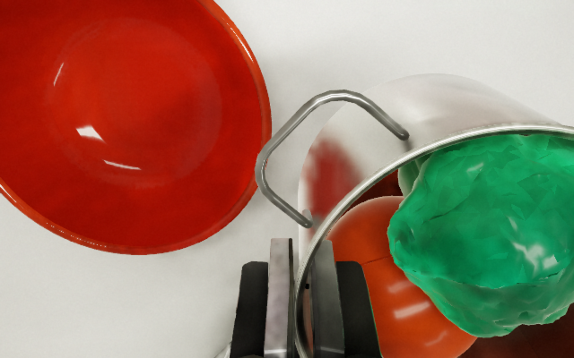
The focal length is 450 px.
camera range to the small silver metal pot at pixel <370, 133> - 115 millimeters
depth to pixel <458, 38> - 262 millimeters
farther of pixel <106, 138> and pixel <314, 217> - Pixel <106, 138>
